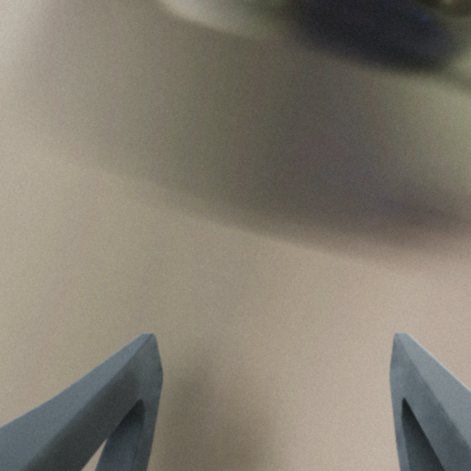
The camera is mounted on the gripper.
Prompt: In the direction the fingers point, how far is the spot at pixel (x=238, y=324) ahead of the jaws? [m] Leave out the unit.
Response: 0.333

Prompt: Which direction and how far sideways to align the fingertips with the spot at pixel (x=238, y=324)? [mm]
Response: left by 61

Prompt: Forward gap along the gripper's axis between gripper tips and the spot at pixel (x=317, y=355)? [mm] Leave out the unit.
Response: 309

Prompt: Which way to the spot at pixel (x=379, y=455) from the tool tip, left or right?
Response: right

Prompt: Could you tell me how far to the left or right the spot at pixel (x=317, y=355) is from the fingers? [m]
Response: right by 0.023

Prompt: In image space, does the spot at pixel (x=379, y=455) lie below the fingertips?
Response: yes

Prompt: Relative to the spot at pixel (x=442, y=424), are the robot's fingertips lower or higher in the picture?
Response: higher

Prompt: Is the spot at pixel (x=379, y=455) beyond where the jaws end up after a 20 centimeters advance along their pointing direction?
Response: yes

